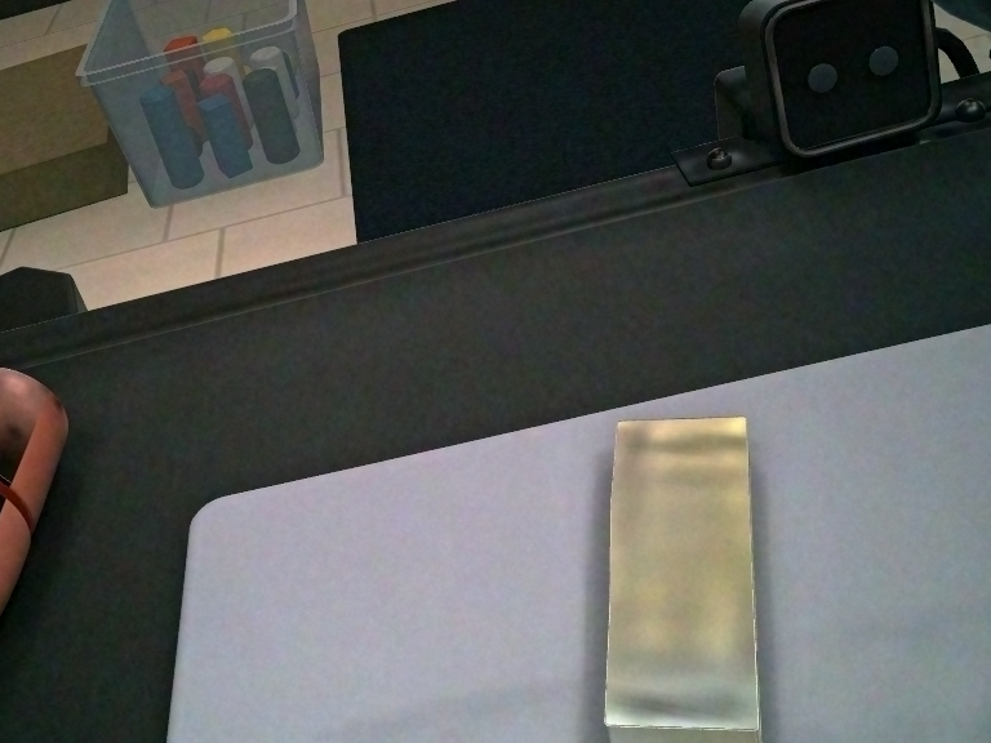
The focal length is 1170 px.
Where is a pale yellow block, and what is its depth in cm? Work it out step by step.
Pixel: (681, 529)
Endpoints: (610, 584), (754, 579)
Size in the image = sqrt((754 - 610)**2 + (584 - 579)**2) = 144 px
True size ~ 2.6 cm
Distance = focal length * true size / size in the image = 1170 * 2.6 / 144 = 21.1 cm
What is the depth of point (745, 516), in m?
0.22
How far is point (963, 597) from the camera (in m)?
0.21
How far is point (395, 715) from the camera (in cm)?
22.0
